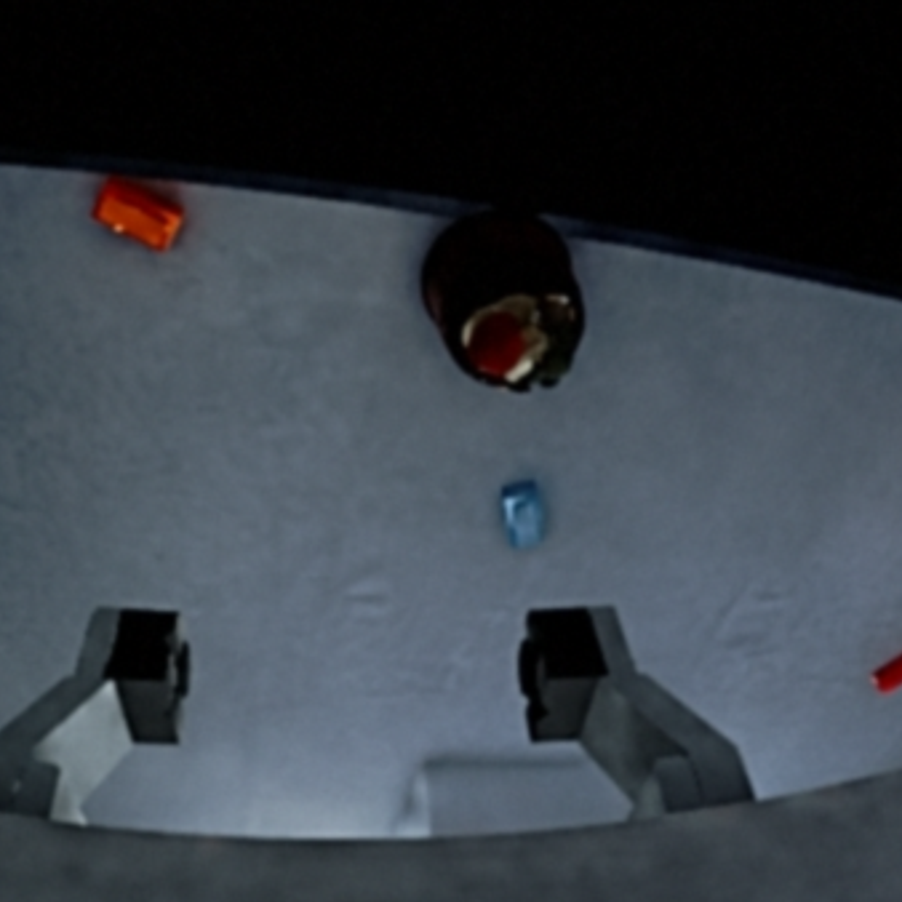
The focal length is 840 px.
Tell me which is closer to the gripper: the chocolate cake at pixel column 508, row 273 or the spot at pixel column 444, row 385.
chocolate cake at pixel column 508, row 273
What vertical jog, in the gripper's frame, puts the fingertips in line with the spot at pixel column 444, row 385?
down 75 mm
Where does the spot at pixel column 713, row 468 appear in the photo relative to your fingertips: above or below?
above
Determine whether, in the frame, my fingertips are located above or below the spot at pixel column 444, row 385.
below
